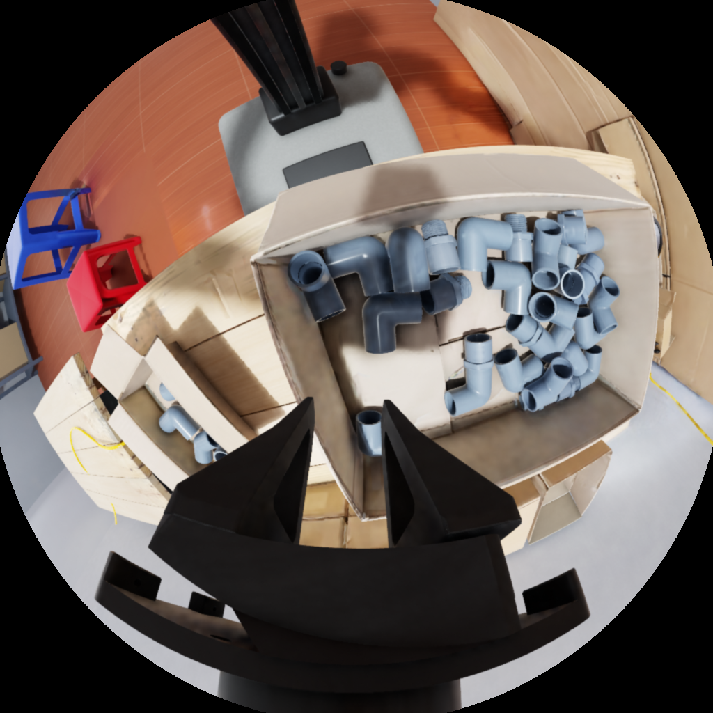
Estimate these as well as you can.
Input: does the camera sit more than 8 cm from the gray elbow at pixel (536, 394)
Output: yep
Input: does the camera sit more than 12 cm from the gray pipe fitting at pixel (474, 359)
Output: yep
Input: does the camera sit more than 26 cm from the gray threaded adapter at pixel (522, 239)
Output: nope
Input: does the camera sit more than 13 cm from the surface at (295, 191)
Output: yep
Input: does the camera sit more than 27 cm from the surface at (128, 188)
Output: yep
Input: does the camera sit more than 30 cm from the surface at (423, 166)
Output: nope
